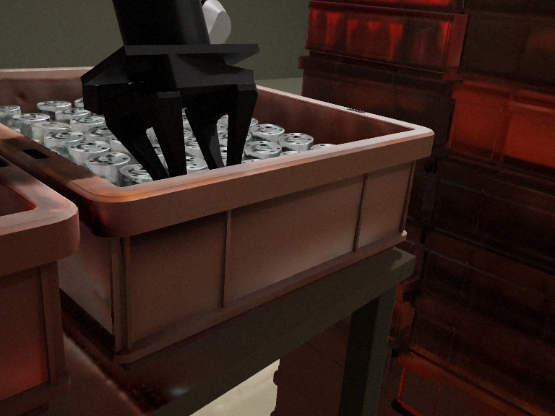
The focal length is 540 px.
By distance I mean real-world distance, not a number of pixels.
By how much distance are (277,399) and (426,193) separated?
679 mm

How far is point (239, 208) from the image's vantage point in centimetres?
36.1

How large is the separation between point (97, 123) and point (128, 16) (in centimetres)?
23.6

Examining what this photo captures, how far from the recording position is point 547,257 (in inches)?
30.07

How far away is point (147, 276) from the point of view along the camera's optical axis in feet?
1.071

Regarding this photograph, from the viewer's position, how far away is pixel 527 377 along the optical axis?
2.704 feet

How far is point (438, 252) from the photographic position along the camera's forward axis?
889 millimetres

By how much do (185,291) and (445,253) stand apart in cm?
62.5

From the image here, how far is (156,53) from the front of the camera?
32.9 cm

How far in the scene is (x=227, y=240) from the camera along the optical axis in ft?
1.183

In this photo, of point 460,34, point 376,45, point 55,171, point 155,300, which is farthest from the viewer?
point 376,45

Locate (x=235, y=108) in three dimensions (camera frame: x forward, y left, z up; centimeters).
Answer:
(37.1, 2.8, 6.8)

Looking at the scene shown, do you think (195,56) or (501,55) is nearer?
(195,56)

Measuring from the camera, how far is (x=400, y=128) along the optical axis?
502 mm

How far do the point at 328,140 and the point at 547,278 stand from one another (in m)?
0.418

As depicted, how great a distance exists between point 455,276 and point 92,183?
709 mm

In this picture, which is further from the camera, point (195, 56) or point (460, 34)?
point (460, 34)

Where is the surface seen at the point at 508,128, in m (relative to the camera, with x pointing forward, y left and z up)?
(0.764, -0.332, 0.114)

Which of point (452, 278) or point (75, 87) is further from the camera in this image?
point (452, 278)

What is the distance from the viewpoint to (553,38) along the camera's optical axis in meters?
0.696

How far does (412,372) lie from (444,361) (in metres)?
0.077

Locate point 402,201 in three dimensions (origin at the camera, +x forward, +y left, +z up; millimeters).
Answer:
(510, -118, 7)

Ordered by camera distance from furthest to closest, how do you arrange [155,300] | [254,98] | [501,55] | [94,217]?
[501,55], [254,98], [155,300], [94,217]
